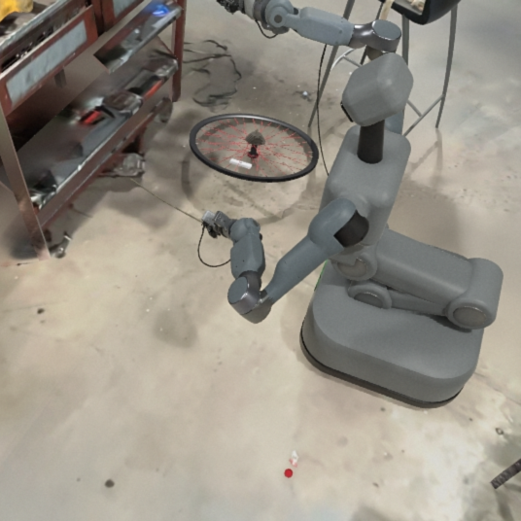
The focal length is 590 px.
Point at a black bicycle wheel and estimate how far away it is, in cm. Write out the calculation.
Pixel: (296, 131)
Edge pixels: (189, 137), (318, 158)
Apparent span = sqrt((318 - 189)^2 + (158 - 137)^2) = 131 px
True span ≈ 59.4 cm
Distance = focal length * true span / apparent span = 590 * 59.4 / 131 = 267.5 cm
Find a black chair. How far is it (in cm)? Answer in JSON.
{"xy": [409, 14], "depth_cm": 221.4}
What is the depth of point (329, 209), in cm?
158.4
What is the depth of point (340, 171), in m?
1.635
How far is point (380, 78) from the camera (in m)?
1.420
